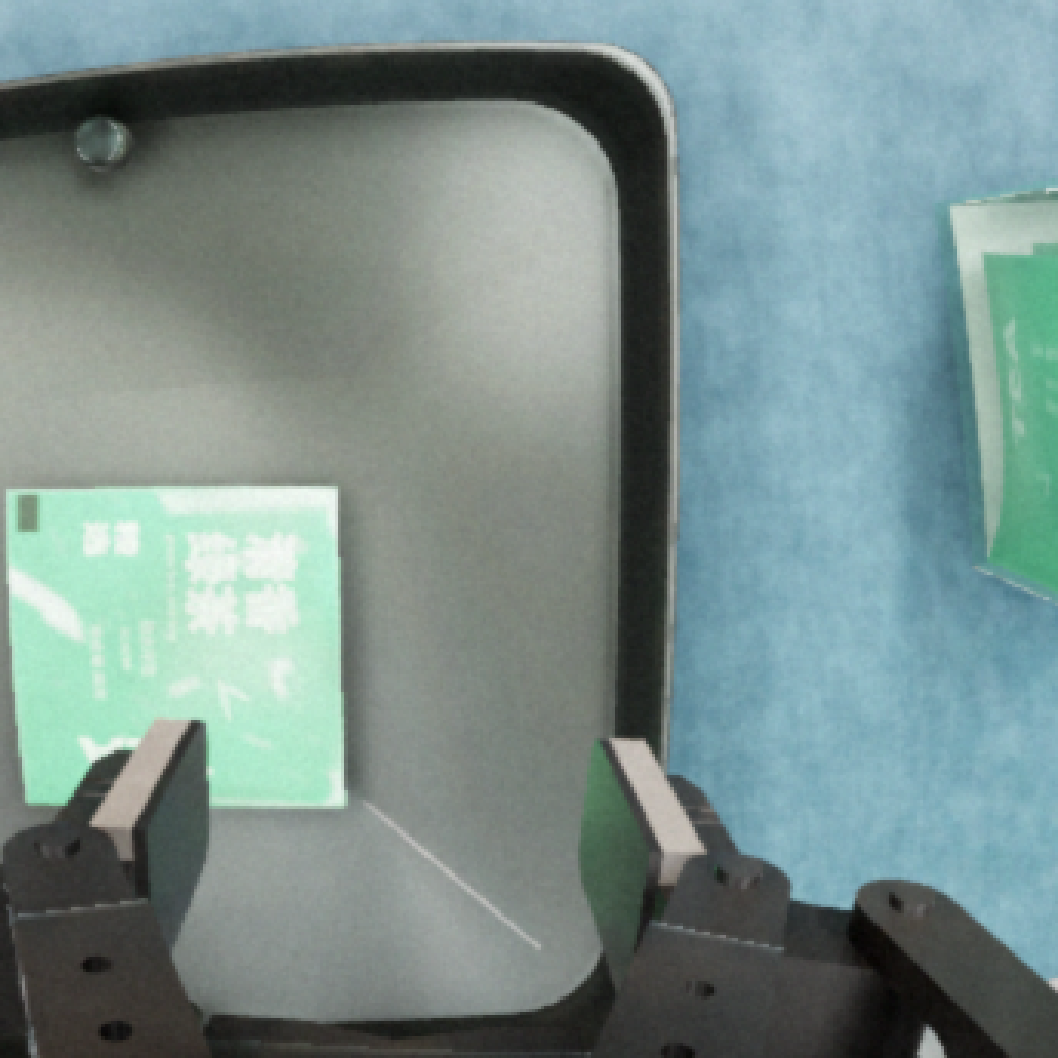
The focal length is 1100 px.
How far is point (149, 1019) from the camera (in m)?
0.076
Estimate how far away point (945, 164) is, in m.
0.261
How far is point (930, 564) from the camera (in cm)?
29.4
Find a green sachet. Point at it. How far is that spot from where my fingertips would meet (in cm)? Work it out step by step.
Where the fingertips would meet: pixel (397, 801), depth ≈ 15.4 cm
Green sachet: pixel (118, 598), depth ≈ 27.9 cm
Forward = object depth - fingertip depth = 27.9 - 15.4 = 12.5 cm
Right of the fingertips ≈ -7.6 cm
Down from the fingertips ≈ -3.7 cm
Straight-line distance = √(forward² + right² + down²) = √(12.5² + (-7.6)² + (-3.7)²) = 15.1 cm
